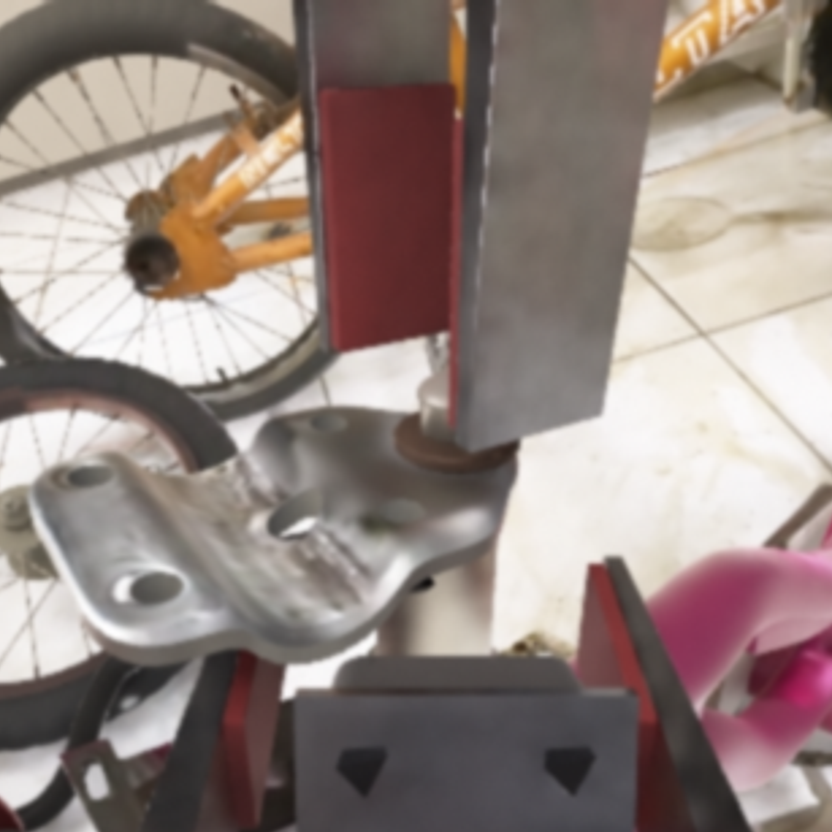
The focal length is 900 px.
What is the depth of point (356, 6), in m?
0.134
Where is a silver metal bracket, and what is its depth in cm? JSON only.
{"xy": [437, 565], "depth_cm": 12.8}
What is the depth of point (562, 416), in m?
0.131
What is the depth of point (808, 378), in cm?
86.6
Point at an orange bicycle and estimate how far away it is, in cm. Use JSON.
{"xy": [180, 210], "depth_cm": 81.2}
